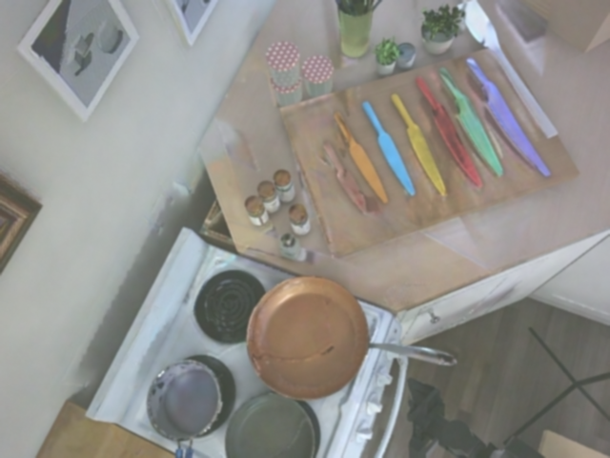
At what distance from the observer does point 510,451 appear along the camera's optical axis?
843 mm

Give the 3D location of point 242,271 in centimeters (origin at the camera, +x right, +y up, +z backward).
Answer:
(-16.7, -11.3, -137.9)

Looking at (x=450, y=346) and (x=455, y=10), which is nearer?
(x=455, y=10)

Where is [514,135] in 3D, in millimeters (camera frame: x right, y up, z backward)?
(569, 253, -1402)

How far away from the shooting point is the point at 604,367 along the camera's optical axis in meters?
2.04

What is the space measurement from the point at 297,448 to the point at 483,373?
45.49 inches

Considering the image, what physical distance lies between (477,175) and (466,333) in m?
0.98

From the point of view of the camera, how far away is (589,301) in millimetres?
1920

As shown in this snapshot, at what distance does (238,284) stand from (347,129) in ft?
1.72

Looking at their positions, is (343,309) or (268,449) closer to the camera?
(268,449)

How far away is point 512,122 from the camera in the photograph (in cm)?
141.7

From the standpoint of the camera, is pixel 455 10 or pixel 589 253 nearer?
pixel 455 10

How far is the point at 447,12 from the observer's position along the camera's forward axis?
1485 millimetres

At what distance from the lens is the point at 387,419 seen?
6.680 ft

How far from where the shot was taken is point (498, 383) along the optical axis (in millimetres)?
2051

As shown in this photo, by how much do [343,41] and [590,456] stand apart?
1289 millimetres

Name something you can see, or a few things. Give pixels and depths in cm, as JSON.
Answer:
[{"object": "saucepan", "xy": [177, 412], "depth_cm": 124.3}, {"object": "yellow kitchen knife", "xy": [424, 156], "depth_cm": 140.1}, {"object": "cabinet door", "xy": [429, 325], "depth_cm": 181.0}, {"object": "blue kitchen knife", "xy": [398, 165], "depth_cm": 139.8}, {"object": "bushy plant", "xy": [442, 27], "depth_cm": 148.9}, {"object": "lilac kitchen knife", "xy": [511, 131], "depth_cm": 140.8}]

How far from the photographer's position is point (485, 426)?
1997 mm
